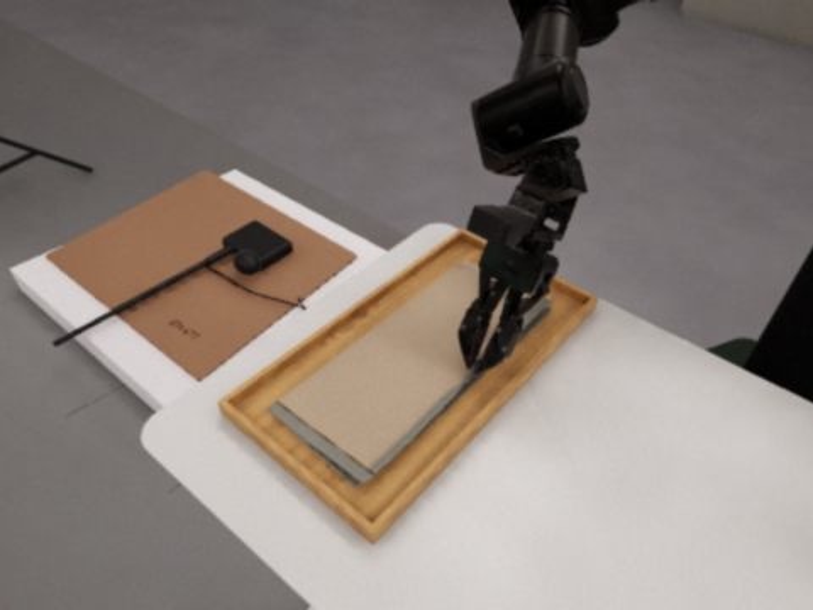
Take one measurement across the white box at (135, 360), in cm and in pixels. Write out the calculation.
Physical size ≈ 13.0 cm
Edge pixels: (119, 379), (151, 344)
Size in pixels = √((151 - 119)² + (379 - 344)²) = 47 px
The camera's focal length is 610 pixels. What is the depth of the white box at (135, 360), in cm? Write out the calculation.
Depth = focal length × physical size / size in pixels = 610 × 13.0 / 47 = 168.7 cm
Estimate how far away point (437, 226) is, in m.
1.08
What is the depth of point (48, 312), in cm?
193.7
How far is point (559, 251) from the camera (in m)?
2.30
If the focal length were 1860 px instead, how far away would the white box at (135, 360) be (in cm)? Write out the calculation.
Depth = focal length × physical size / size in pixels = 1860 × 13.0 / 47 = 514.5 cm
